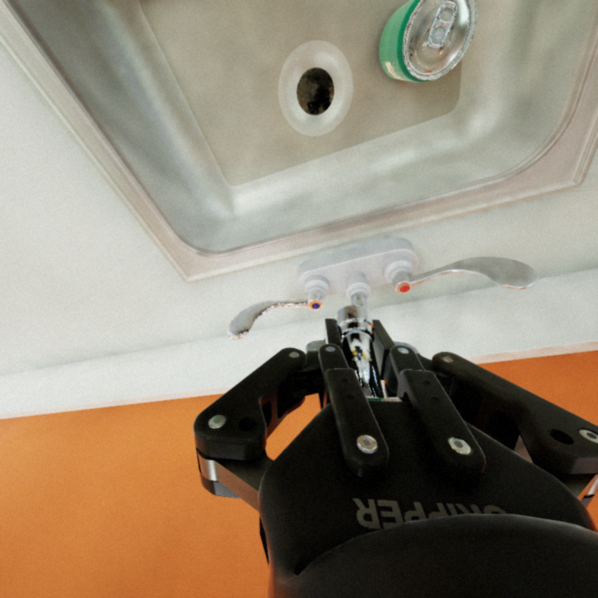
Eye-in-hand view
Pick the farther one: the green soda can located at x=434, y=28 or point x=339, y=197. point x=339, y=197
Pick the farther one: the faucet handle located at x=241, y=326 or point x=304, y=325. point x=304, y=325
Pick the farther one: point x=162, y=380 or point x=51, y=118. point x=162, y=380
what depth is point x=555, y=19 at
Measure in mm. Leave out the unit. 212
